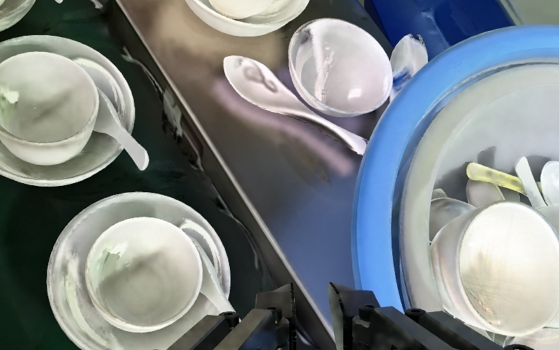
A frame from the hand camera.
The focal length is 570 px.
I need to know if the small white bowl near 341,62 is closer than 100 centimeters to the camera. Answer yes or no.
yes
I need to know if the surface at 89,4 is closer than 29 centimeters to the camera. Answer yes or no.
no
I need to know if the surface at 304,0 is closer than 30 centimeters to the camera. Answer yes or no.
no
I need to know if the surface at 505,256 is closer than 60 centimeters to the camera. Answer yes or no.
yes
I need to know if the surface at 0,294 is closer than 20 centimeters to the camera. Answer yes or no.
no
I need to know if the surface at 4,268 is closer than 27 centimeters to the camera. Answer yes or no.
no
